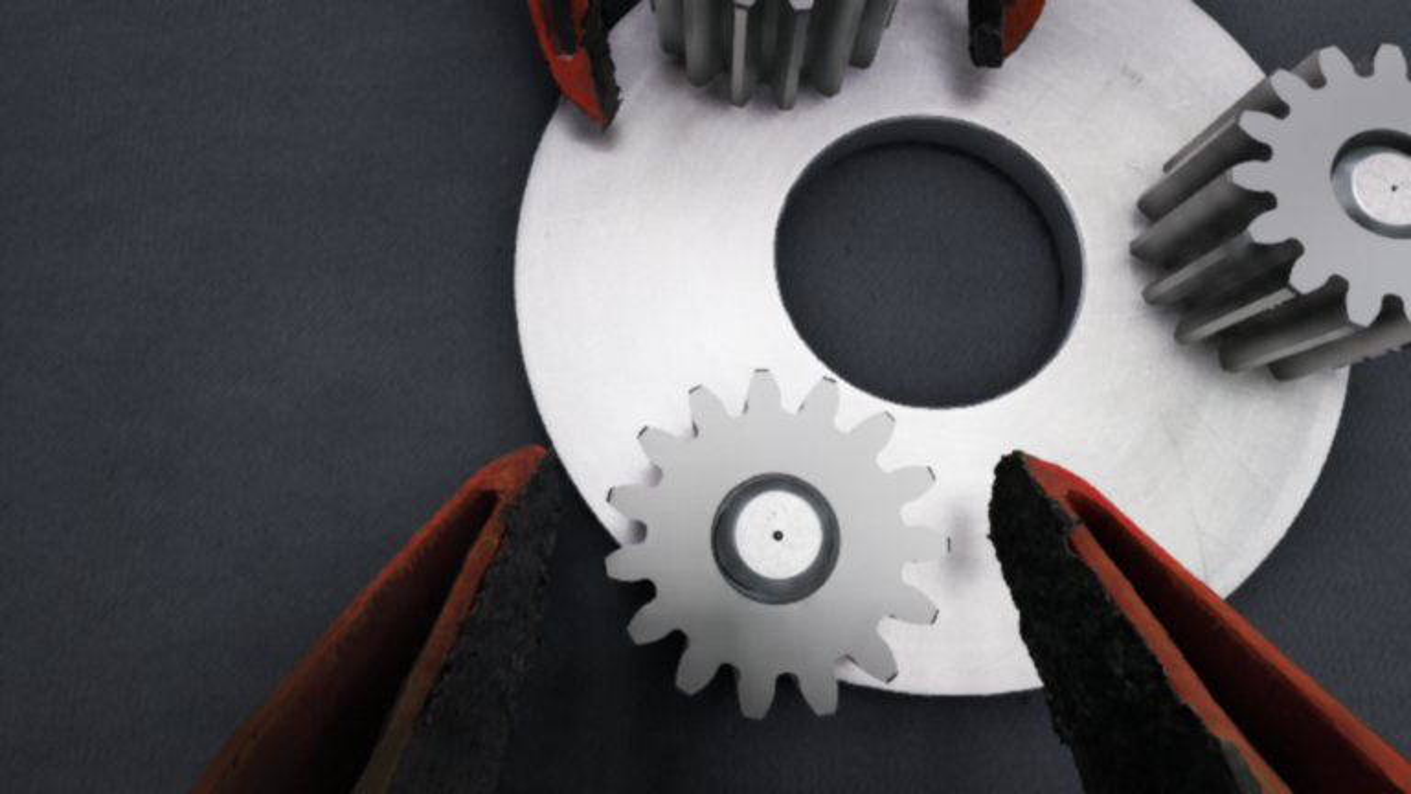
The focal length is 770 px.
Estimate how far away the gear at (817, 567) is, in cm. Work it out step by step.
Actual size ≈ 3.6 cm
Edge pixels: (658, 485), (928, 624)
Apparent size = √((928 − 658)² + (624 − 485)²) = 304 px
Distance from the camera = focal length × actual size ÷ apparent size = 770 × 3.6 ÷ 304 = 9.1 cm
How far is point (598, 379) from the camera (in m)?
0.123
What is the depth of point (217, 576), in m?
0.126
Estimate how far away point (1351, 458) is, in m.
0.128
